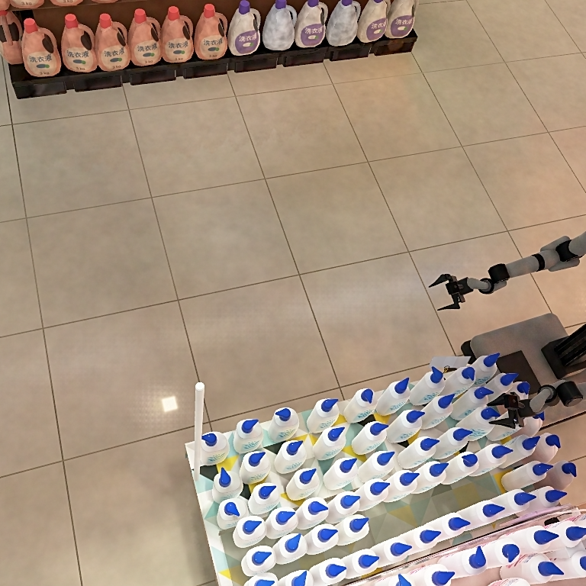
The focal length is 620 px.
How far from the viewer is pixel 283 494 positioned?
2044mm

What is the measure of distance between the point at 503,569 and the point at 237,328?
60.50 inches

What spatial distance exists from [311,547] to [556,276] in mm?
2181

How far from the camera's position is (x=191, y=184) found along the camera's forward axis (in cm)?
323.9

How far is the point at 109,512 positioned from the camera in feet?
8.032

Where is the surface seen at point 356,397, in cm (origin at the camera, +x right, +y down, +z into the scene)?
(20.8, 34.0, 203.3)

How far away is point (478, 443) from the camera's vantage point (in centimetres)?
222.4

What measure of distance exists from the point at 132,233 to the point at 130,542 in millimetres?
1420

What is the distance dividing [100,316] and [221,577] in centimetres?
136.7

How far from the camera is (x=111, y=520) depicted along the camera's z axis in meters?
2.435

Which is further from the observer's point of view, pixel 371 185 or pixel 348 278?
pixel 371 185

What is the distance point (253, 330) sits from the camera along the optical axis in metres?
2.900

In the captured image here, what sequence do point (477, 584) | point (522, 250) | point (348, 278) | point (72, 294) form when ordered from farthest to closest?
point (522, 250), point (348, 278), point (72, 294), point (477, 584)

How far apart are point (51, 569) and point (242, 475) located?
3.069 feet

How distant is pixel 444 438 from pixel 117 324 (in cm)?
154.2

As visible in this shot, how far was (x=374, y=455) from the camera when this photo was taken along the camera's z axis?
1.946 meters

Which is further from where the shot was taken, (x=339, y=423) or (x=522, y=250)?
(x=522, y=250)

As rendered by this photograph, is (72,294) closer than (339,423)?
No

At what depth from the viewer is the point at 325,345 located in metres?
2.917

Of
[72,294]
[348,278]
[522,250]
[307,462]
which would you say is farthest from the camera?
[522,250]

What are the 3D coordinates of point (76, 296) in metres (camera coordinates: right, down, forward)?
(-0.992, 0.016, 2.855)

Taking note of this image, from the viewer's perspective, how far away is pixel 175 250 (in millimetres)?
3041

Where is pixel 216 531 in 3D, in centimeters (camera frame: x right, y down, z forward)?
(-24.2, 75.2, 196.2)
